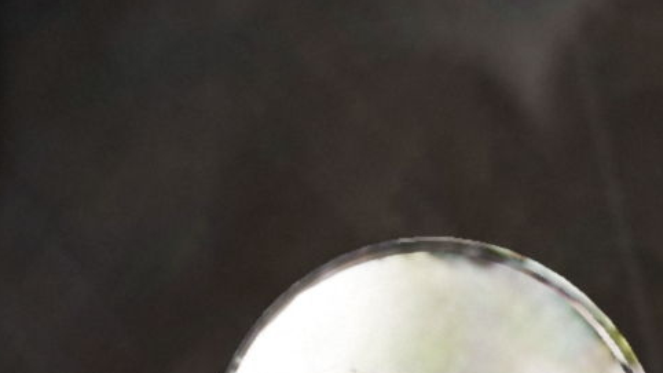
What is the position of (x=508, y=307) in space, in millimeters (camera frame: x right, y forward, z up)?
(21, 121, -15)

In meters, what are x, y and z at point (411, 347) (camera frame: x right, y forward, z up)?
(0.010, 0.121, -0.019)

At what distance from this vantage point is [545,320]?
121mm

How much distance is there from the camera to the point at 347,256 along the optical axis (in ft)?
0.40

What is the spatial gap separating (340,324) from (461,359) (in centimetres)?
1.5

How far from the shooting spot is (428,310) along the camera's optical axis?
12.2 cm

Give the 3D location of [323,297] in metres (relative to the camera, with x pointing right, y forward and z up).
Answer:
(-0.001, 0.123, -0.014)

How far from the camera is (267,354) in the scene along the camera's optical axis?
122 mm

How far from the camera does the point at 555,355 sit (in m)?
0.12

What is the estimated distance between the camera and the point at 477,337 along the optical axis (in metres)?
0.12

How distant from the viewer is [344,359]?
122 millimetres

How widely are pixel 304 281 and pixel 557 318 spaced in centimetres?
3.1

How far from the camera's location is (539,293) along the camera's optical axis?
0.12 metres

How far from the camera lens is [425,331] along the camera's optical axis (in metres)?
0.12

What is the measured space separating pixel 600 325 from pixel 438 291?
0.064 feet
